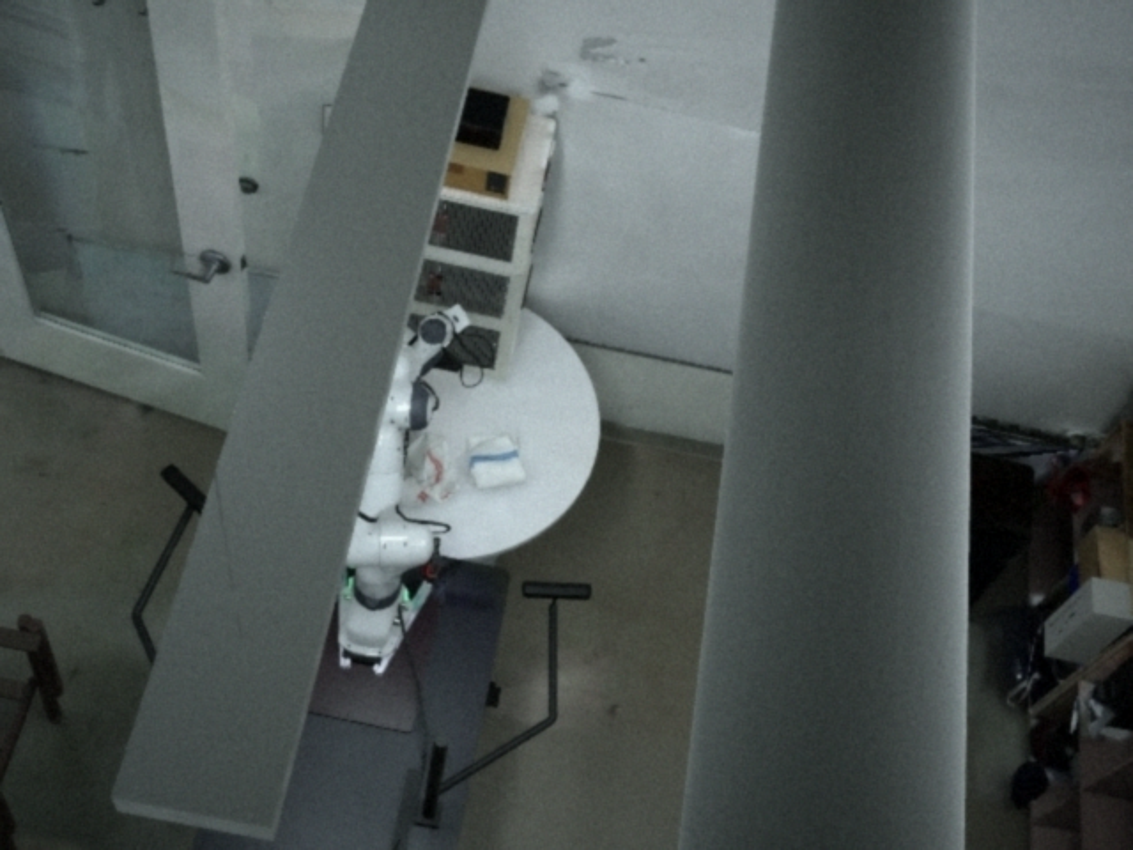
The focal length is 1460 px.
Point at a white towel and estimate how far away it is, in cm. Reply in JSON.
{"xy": [422, 475], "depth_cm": 395.3}
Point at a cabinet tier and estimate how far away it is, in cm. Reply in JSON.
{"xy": [500, 252], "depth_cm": 376.8}
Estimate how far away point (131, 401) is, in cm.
492.4
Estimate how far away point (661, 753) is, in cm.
456.1
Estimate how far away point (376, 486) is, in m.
3.351
